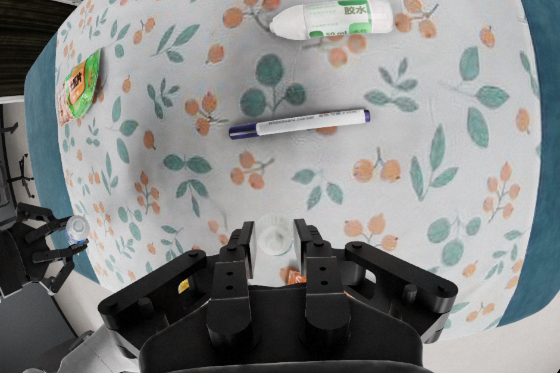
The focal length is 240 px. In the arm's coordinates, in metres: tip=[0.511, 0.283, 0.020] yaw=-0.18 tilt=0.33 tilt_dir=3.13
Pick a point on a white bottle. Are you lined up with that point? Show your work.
White bottle: at (352, 20)
Spot straight below the gripper: (305, 189)
Gap right in the picture ≈ 0.056 m
Gap up in the picture ≈ 0.162 m
Picture right, in the arm's axes = (cos(yaw), sin(yaw)) = (cos(-0.18), sin(-0.18)) = (0.984, -0.179)
Picture up, in the arm's axes = (-sin(yaw), cos(yaw)) = (0.179, 0.984)
Move = gap right · picture right + gap up · picture up = 0.056 · (0.984, -0.179) + 0.162 · (0.179, 0.984) = (0.084, 0.149) m
New position = tip + move = (0.511, 0.283) + (0.084, 0.149) = (0.595, 0.432) m
Length of the move = √(0.084² + 0.149²) = 0.171 m
Lined up (within 0.02 m)? 0.171 ≥ 0.02, so no
